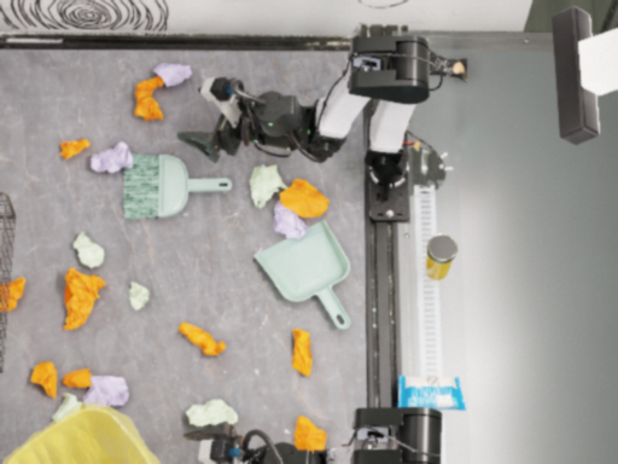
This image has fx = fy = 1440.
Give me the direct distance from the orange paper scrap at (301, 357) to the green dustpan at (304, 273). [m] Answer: 0.16
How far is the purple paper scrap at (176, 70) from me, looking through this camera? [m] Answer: 2.69
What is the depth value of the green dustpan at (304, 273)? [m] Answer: 2.55
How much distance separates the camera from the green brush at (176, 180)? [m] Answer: 2.61
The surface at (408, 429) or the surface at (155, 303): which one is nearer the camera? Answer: surface at (408, 429)
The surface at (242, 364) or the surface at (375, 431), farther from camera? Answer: surface at (242, 364)
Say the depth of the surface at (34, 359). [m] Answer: 2.48
